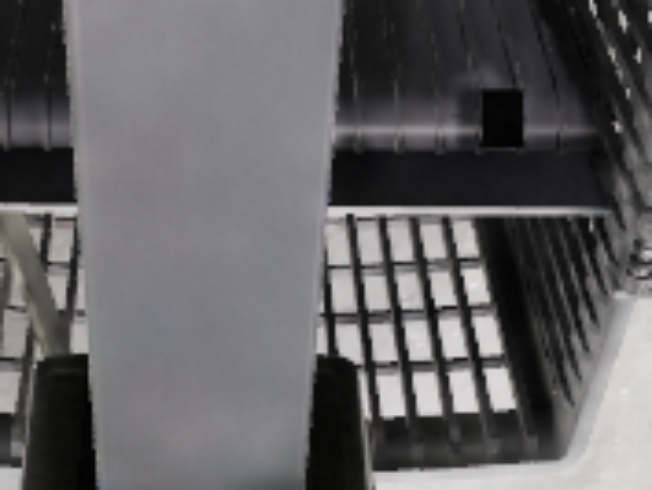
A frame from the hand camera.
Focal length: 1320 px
### From this vantage point, how far off is the surface at [237, 219]? Reply in plain English.
From the lens, the surface at [237, 219] is about 3.4 inches away.

### From this vantage point, how far off is the surface at [359, 93]? Reply in plain English.
From the lens, the surface at [359, 93] is about 9.2 inches away.

### From this vantage point, how far off is the surface at [547, 57]? Reply in plain English.
From the lens, the surface at [547, 57] is about 9.7 inches away.

### From this vantage point, how far off is the surface at [34, 473]? Reply in plain English.
From the lens, the surface at [34, 473] is about 4.3 inches away.

### From this vantage point, how far off is the surface at [226, 200]? Reply in plain English.
From the lens, the surface at [226, 200] is about 3.3 inches away.

### From this vantage point, how far off is the surface at [558, 340]? Reply in plain English.
From the lens, the surface at [558, 340] is about 10.4 inches away.

### Camera-to-surface at [263, 156] range? Reply in plain English.
The depth of the surface at [263, 156] is 3.3 inches.

